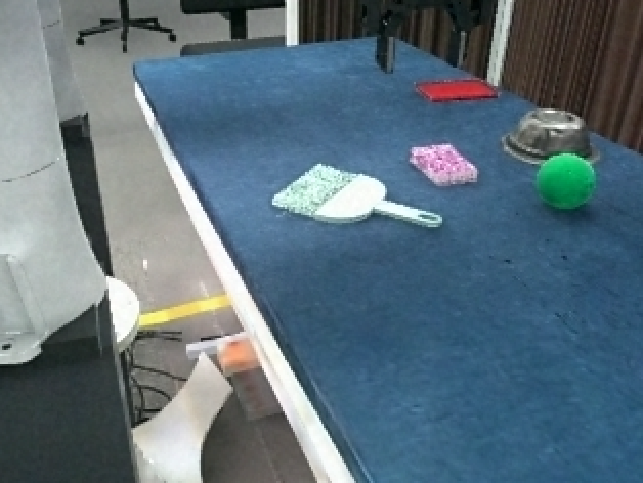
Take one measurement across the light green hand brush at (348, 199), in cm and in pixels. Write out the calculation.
True size: about 19.2 cm
Endpoints: (291, 185), (442, 223)
Apparent size = sqrt((442 - 291)^2 + (223 - 185)^2) = 156 px
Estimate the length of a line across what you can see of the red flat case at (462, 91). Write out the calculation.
True size: about 13.9 cm
Endpoints: (415, 91), (497, 91)
Apparent size = 497 - 415 = 82 px
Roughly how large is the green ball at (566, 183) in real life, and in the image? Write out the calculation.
True size: about 6.4 cm
Endpoints: (566, 153), (566, 208)
Apparent size = 208 - 153 = 55 px
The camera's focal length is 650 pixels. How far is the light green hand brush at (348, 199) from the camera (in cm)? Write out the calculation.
Distance from the camera = focal length * true size / apparent size = 650 * 19.2 / 156 = 80.0 cm
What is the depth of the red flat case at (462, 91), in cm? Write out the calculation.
Distance from the camera = focal length * true size / apparent size = 650 * 13.9 / 82 = 110.2 cm
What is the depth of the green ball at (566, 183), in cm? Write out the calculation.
Distance from the camera = focal length * true size / apparent size = 650 * 6.4 / 55 = 75.6 cm
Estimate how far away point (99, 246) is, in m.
1.077
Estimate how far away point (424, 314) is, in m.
0.601
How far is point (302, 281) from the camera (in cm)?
64.8
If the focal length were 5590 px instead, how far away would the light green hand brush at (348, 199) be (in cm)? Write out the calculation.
Distance from the camera = focal length * true size / apparent size = 5590 * 19.2 / 156 = 688.0 cm
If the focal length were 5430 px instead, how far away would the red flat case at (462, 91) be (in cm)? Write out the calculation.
Distance from the camera = focal length * true size / apparent size = 5430 * 13.9 / 82 = 920.5 cm
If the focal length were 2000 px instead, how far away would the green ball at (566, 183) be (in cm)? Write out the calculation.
Distance from the camera = focal length * true size / apparent size = 2000 * 6.4 / 55 = 232.7 cm
